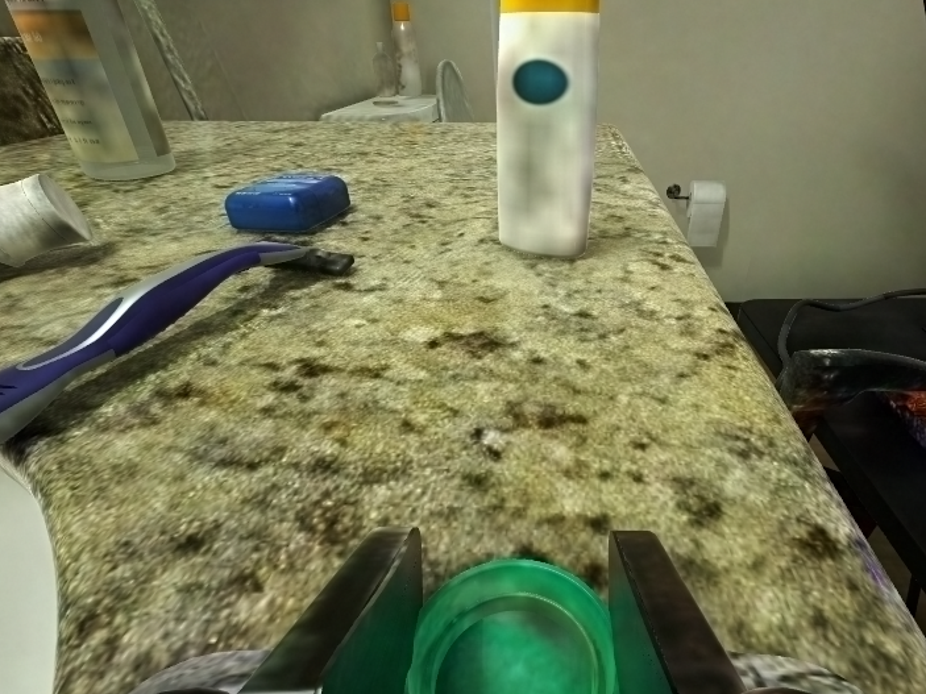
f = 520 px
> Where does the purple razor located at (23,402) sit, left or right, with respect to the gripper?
Left for the purple razor located at (23,402).
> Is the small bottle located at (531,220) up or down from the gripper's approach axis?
In the gripper's own frame, the vertical direction toward the small bottle located at (531,220) is up.
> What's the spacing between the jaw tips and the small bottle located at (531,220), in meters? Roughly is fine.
0.17 m away.
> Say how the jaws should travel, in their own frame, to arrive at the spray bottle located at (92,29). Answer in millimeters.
Measured from the fingertips in the gripper frame, the spray bottle located at (92,29) lies 256 mm to the left, 212 mm up and 242 mm forward.
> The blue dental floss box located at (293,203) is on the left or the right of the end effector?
I'd say left.
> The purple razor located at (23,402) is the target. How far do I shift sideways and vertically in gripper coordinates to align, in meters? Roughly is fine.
In the gripper frame, pointing the fingers straight at the purple razor located at (23,402) calls for a shift of 0.11 m to the left and 0.02 m up.
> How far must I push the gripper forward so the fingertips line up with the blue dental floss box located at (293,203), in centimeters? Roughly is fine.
The blue dental floss box located at (293,203) is 17 cm ahead.
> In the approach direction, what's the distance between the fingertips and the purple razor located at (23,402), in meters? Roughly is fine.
Something like 0.04 m.
